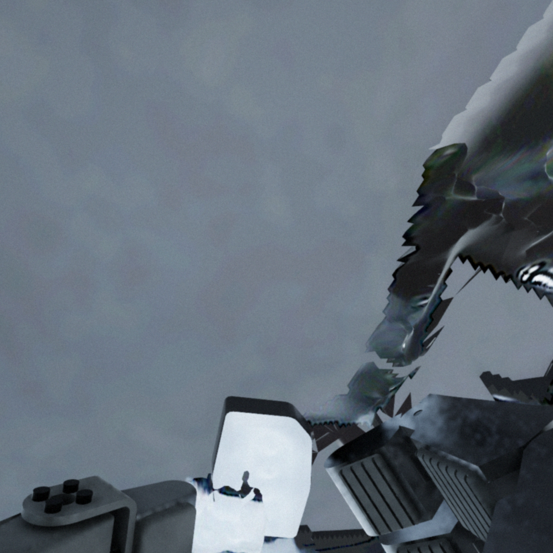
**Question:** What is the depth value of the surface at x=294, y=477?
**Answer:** 0.138 metres

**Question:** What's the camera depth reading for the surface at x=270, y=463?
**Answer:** 0.134 metres

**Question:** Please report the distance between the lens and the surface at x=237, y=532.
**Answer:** 0.135 metres

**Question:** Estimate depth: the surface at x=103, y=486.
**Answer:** 0.112 metres

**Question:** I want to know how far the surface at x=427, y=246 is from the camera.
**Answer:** 0.110 metres

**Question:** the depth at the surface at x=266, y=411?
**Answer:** 0.129 metres

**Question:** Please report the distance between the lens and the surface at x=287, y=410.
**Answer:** 0.132 metres

